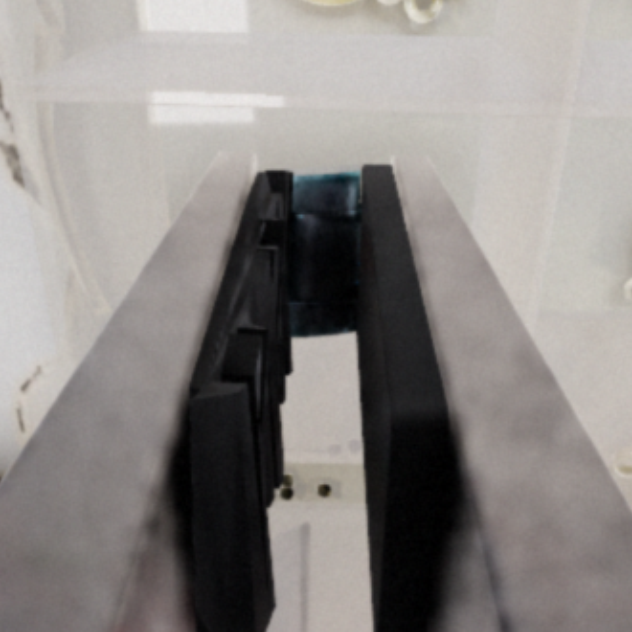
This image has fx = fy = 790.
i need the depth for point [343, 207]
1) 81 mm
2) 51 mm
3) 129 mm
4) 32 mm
1) 81 mm
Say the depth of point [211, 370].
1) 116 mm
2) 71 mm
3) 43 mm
3) 43 mm
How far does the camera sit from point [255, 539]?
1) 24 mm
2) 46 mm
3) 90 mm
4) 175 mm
2) 46 mm
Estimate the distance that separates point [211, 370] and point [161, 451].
8 mm
